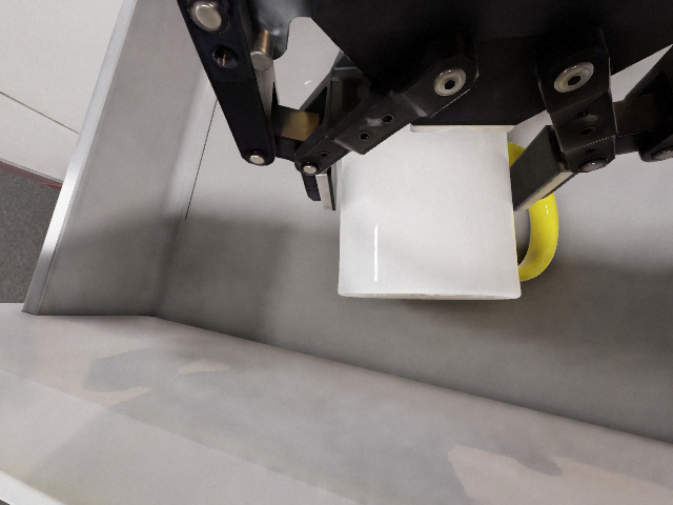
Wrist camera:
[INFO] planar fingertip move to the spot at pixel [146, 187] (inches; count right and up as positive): -7.3, 1.4
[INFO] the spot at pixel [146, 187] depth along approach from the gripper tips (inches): 1.3
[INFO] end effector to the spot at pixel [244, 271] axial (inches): 2.1
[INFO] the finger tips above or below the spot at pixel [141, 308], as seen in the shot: above
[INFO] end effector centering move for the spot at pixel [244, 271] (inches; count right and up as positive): -4.5, -0.9
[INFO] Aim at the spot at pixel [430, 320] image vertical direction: down
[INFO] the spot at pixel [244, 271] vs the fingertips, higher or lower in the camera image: lower
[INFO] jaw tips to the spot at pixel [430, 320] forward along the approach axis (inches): 1.3
